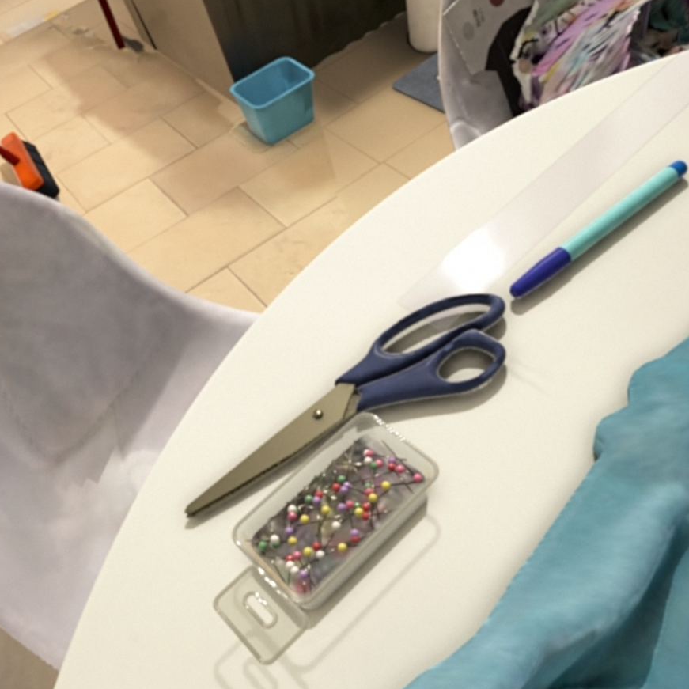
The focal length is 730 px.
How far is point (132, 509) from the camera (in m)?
0.375
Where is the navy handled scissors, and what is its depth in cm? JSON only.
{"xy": [399, 383], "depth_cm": 37.6}
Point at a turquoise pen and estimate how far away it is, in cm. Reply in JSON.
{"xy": [588, 233], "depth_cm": 41.4}
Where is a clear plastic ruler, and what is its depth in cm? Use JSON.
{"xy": [550, 199], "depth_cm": 44.9}
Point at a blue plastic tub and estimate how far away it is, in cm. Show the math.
Location: (277, 91)
Opposite edges: (245, 119), (312, 81)
Size in the image = √((312 - 245)² + (119 - 81)²) = 77 px
Actual size ≈ 19.4 cm
Depth = focal length × actual size / size in the image = 730 × 19.4 / 77 = 183.9 cm
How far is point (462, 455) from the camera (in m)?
0.356
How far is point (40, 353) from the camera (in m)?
0.741
